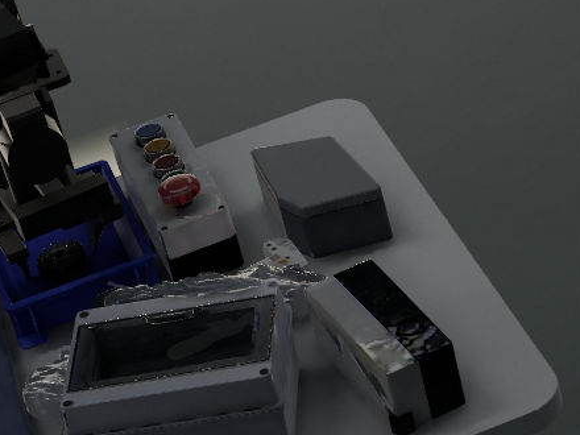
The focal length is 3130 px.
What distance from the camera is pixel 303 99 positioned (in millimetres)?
4614

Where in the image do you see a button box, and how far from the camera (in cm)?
(187, 210), 297.8 cm

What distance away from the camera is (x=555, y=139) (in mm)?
4376

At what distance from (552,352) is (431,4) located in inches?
36.50

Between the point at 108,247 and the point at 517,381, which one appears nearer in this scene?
the point at 517,381

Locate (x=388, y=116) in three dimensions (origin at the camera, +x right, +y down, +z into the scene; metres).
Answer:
(0.142, -0.145, 4.523)

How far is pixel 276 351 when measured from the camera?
2.727 metres

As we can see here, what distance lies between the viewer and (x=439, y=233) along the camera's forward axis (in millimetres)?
2971

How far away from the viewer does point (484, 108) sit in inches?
176.44

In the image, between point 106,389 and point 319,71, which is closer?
point 106,389

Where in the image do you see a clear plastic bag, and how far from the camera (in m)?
(208, 280), 2.807 m

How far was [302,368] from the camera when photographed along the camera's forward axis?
2.846 m

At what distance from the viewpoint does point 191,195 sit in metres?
2.967

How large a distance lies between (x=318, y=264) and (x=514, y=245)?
4.076 ft

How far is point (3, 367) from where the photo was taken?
288.6cm

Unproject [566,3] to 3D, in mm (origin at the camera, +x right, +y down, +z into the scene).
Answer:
(411, -318, 4667)

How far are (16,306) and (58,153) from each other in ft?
0.546

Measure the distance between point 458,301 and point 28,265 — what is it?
1.424 feet

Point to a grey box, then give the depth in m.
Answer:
(317, 194), 2.964 m

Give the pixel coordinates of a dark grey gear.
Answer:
(74, 259)

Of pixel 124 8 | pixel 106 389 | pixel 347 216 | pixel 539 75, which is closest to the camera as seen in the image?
pixel 106 389
